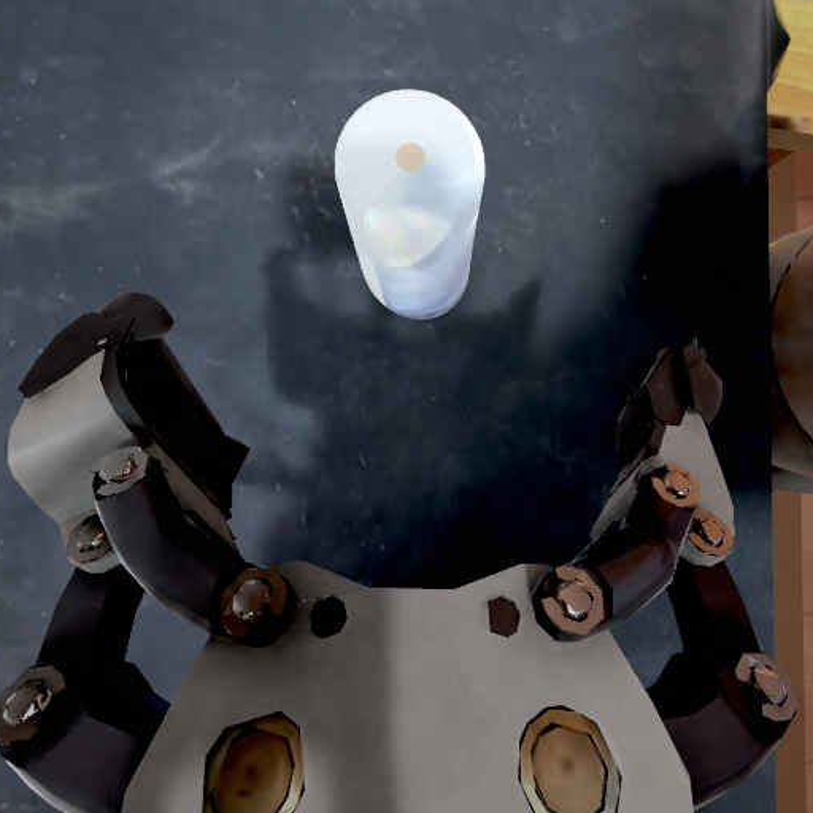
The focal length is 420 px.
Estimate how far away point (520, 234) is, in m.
0.246
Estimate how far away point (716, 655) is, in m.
0.072
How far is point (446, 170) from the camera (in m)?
0.163
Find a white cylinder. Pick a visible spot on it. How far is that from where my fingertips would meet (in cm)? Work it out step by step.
Where the fingertips would meet: at (422, 320), depth ≈ 12.8 cm
White cylinder: at (400, 142), depth ≈ 16.3 cm
Ahead = object depth - fingertip depth = 16.3 - 12.8 = 3.5 cm
Right of the fingertips ≈ -0.9 cm
Down from the fingertips ≈ -7.4 cm
Total distance = √(ahead² + right² + down²) = √(3.5² + (-0.9)² + (-7.4)²) = 8.2 cm
